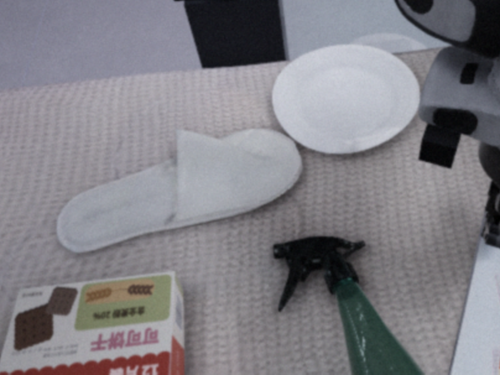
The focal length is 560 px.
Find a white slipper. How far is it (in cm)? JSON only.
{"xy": [244, 157], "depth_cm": 63.0}
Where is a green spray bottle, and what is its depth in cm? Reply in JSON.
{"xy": [381, 355], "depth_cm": 44.7}
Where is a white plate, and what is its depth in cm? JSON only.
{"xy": [345, 83], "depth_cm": 70.8}
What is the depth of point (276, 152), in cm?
64.0
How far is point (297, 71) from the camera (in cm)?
71.4
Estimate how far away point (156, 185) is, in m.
0.627
